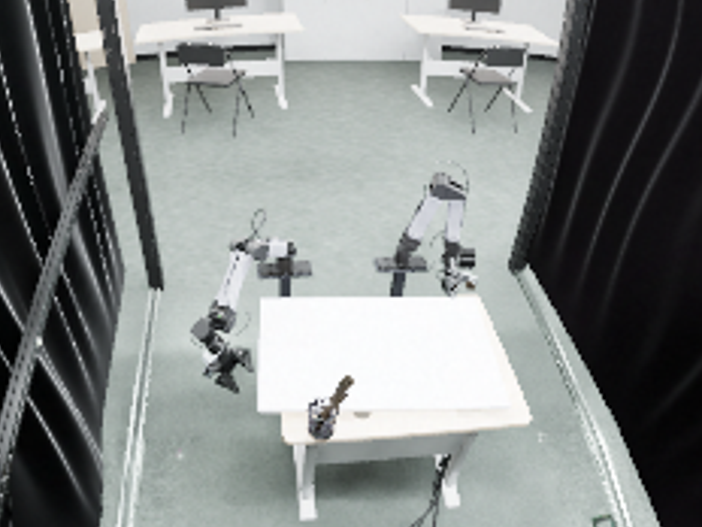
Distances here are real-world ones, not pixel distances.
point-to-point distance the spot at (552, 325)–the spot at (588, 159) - 0.92 meters
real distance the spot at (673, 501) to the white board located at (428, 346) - 1.22 meters
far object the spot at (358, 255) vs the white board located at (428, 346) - the spot at (358, 255)
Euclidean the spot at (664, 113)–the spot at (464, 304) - 1.16 meters
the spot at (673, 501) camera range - 1.94 meters
